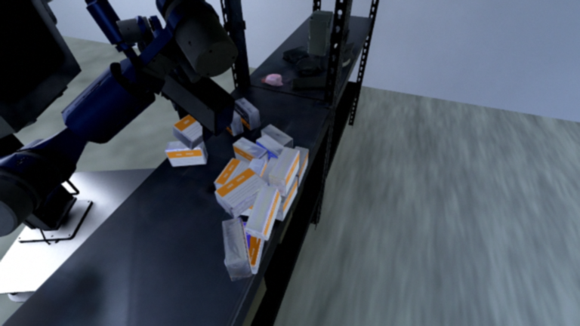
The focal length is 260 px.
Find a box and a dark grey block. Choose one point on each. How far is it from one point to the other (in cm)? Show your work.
Box: at (258, 216), depth ≈ 45.5 cm
Dark grey block: at (321, 27), depth ≈ 103.1 cm
Offset across the image ≈ 64.6 cm
Depth offset = 103.1 − 45.5 = 57.6 cm
Straight-line distance = √(offset across the image² + depth offset²) = √(64.6² + 57.6²) = 86.6 cm
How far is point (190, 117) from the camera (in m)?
0.578
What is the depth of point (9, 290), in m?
0.831
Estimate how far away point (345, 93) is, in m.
1.662
